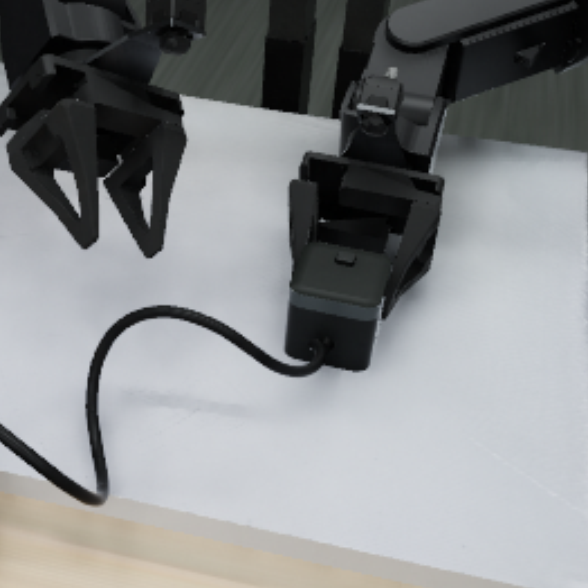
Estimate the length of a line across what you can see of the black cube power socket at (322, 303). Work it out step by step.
Actual size: about 6.1 cm
Opposite edges: (287, 296), (381, 315)
Apparent size = sqrt((381 - 287)^2 + (315 - 296)^2) = 96 px
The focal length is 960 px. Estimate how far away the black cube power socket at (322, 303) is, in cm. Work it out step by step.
Distance from the camera = focal length * actual size / apparent size = 960 * 6.1 / 96 = 61.0 cm
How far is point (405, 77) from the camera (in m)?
0.72
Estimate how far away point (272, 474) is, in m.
0.57
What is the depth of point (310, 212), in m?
0.66
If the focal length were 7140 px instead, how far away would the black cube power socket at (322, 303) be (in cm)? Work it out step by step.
Distance from the camera = focal length * actual size / apparent size = 7140 * 6.1 / 96 = 453.7 cm
